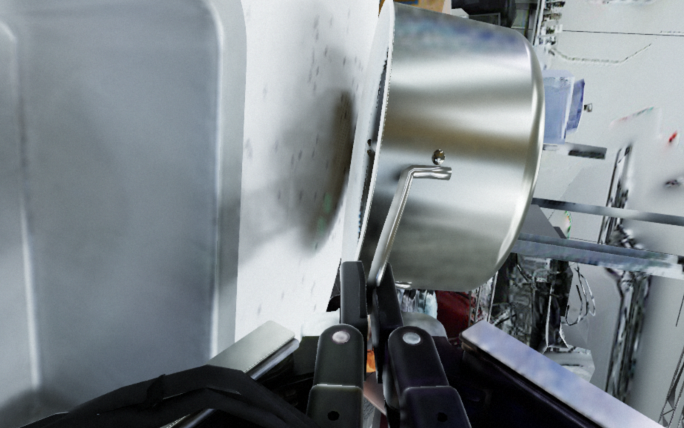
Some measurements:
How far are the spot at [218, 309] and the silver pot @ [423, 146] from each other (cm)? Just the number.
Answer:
8.7
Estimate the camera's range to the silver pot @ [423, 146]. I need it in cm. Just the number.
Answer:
16.7
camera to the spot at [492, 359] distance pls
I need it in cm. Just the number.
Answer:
12.0
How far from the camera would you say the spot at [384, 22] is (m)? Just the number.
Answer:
0.236
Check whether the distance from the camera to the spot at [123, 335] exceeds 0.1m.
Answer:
yes
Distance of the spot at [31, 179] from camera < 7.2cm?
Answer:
no
